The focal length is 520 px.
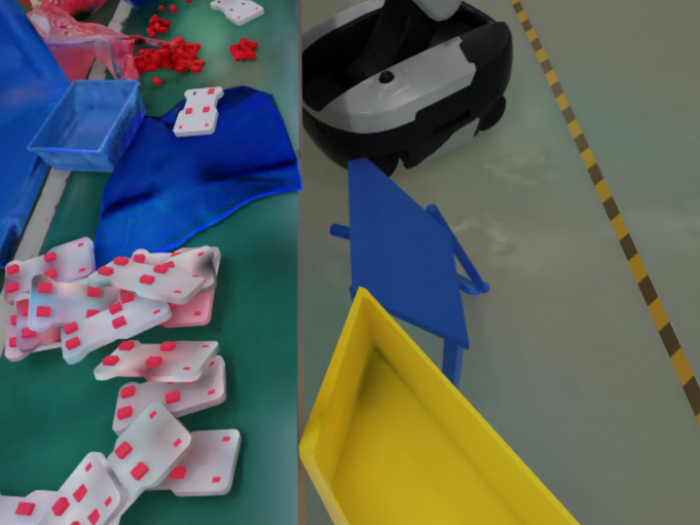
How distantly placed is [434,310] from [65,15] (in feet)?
3.150

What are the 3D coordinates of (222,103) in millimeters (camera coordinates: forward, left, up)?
(968, 233, 292)

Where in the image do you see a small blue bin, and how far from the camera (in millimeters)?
(97, 117), 991 millimeters

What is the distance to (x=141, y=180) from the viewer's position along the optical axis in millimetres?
866

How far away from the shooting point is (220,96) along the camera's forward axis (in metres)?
0.977

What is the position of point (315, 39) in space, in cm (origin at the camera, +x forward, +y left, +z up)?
(178.0, 11.7, 75.3)

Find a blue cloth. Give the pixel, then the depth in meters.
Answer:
(246, 152), 0.877 meters

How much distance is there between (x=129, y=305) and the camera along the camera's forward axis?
25.56 inches

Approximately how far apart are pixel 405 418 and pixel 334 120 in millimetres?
1132

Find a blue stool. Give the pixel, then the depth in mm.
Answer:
(398, 273), 1067 mm

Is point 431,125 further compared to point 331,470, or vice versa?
point 431,125

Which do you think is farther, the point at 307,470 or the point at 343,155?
the point at 343,155

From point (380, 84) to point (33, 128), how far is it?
93.0cm

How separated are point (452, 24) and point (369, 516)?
180.6cm

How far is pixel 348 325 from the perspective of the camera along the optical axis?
658mm

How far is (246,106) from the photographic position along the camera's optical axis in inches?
37.58

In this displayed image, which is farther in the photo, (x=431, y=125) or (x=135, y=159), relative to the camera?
(x=431, y=125)

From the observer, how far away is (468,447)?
0.642m

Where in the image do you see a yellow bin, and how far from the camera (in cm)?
(450, 474), 65.9 cm

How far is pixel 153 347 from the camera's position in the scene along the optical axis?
0.623m

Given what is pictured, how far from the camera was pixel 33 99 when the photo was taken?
3.439ft
